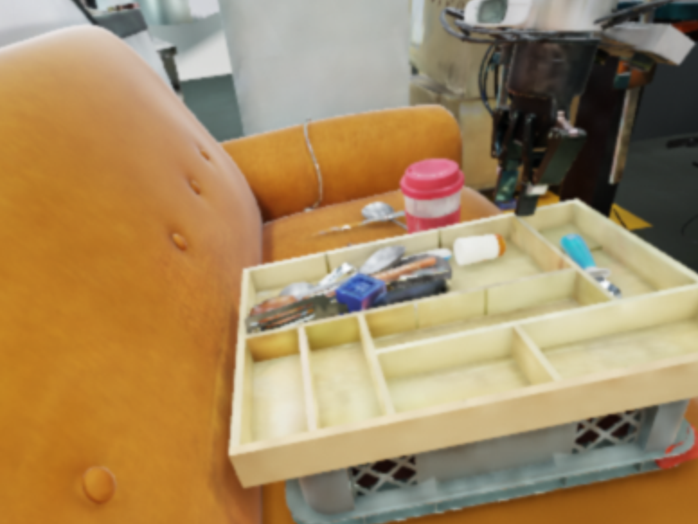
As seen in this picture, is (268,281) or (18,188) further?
(268,281)

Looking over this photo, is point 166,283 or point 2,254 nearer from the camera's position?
point 2,254

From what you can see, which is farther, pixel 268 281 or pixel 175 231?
pixel 268 281

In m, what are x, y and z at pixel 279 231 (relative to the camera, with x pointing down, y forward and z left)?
(-0.064, 1.044, 0.161)

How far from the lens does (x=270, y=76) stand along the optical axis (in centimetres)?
121.6

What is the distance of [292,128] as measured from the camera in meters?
1.17

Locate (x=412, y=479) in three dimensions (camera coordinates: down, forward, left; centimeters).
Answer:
(20.8, 42.4, -6.0)

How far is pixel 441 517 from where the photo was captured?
0.43 m

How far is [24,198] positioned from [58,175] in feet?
0.21

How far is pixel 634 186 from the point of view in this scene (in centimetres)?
212.8

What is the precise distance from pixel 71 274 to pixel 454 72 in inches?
66.08

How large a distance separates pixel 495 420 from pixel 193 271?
1.196 feet

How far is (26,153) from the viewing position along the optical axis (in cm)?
41.7

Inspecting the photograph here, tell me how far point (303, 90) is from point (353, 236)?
0.50 metres

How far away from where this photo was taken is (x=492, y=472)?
43.6 centimetres

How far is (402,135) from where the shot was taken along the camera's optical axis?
117.5 cm

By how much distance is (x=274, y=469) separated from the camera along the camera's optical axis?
35.0 centimetres
